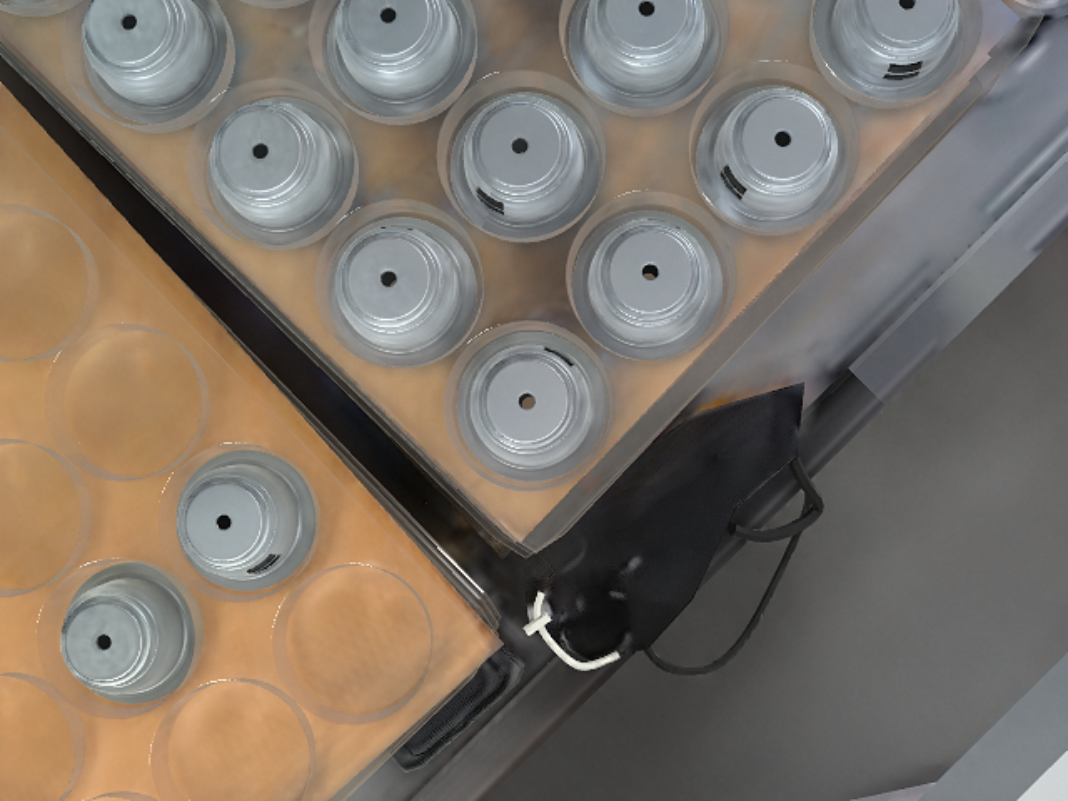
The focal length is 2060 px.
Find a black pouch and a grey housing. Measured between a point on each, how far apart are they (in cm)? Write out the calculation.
Black pouch: at (653, 579), depth ≈ 151.6 cm
Grey housing: at (414, 324), depth ≈ 119.2 cm
Gap across the image ≈ 23.6 cm
Depth gap = 151.6 - 119.2 = 32.4 cm
Total distance = √(gap across the image² + depth gap²) = √(23.6² + 32.4²) = 40.1 cm
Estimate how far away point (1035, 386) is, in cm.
235.5
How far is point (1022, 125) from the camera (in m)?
1.589
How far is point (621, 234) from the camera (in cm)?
118.3
